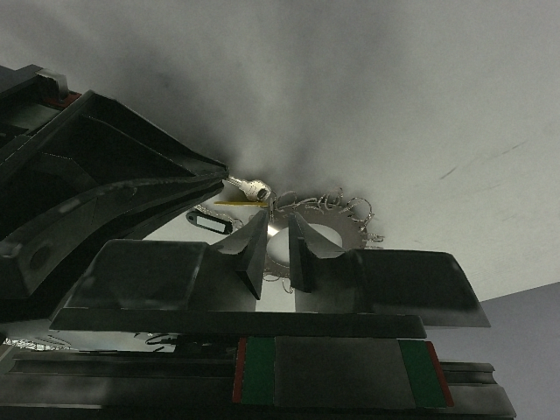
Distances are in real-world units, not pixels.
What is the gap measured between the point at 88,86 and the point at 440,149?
255mm

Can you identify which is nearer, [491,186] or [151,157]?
[151,157]

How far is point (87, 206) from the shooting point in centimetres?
6.3

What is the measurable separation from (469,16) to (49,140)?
20.4 cm

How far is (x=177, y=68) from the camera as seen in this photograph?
0.386 feet

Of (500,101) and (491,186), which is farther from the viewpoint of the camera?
(491,186)

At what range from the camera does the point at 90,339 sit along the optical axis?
1.539 ft

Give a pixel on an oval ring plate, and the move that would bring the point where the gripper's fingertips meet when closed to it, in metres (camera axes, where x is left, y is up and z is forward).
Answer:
(349, 235), offset (-0.076, -0.029, 0.056)

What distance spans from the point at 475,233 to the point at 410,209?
90 mm

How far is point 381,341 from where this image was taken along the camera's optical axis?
28 mm

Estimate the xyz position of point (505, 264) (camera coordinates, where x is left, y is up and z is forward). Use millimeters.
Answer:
(-288, -70, 241)

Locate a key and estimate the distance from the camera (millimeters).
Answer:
[250,189], 161 millimeters

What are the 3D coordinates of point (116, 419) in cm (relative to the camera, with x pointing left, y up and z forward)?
(2.1, -2.7, 2.5)

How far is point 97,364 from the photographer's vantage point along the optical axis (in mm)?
31

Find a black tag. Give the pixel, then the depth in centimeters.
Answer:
[224, 226], 19.6 centimeters

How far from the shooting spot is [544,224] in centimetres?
19.6

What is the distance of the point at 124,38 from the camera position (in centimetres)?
10.9

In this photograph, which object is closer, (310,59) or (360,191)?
(310,59)

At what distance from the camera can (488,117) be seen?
0.434 feet

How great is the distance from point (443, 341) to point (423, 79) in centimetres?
46.6
